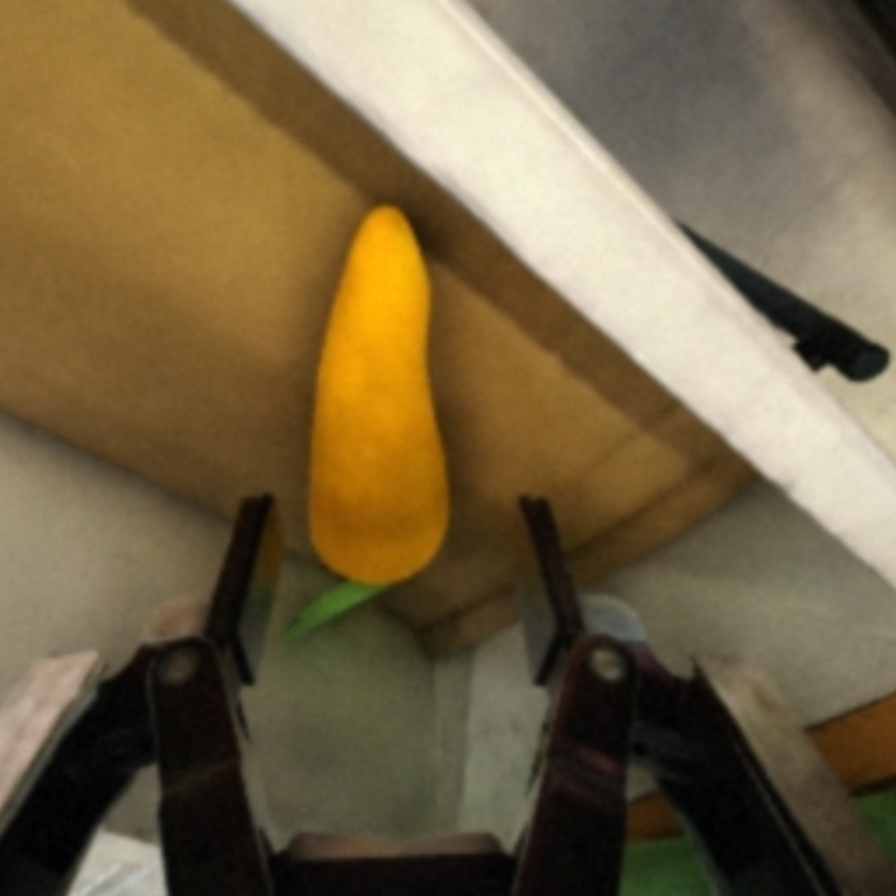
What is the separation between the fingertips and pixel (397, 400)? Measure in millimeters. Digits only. 29
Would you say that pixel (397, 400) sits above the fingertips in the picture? Yep.
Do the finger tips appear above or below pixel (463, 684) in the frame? Above.
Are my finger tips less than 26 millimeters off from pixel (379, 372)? Nope.
